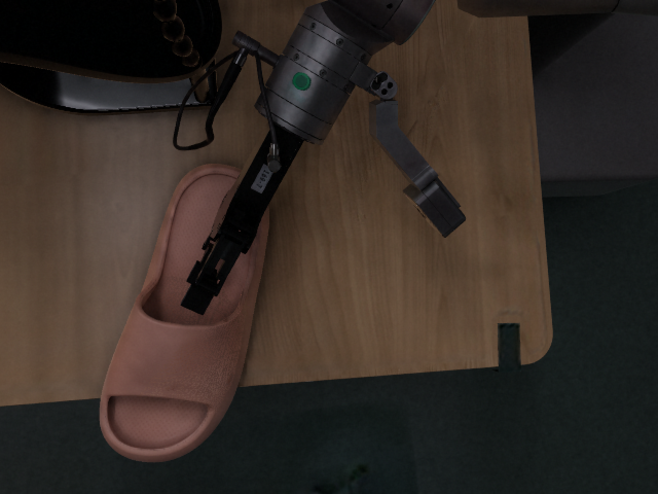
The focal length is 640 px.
The actual distance between the surface at (x=239, y=8) and the surface at (x=390, y=69) is close to 15 centimetres.
The distance from the camera to the surface at (x=390, y=69) comes out to 62 centimetres.
Looking at the surface at (x=453, y=318) and the surface at (x=105, y=60), the one further back is the surface at (x=453, y=318).
Relative to the camera, the surface at (x=380, y=39) sits at a depth of 45 centimetres.
The depth of the surface at (x=239, y=8) is 61 centimetres.
The depth of the surface at (x=511, y=284) is 62 centimetres.
Measured from the camera, the surface at (x=241, y=25) is 61 centimetres away.
The actual distance between the surface at (x=241, y=25) and the surface at (x=380, y=39) is close to 21 centimetres.
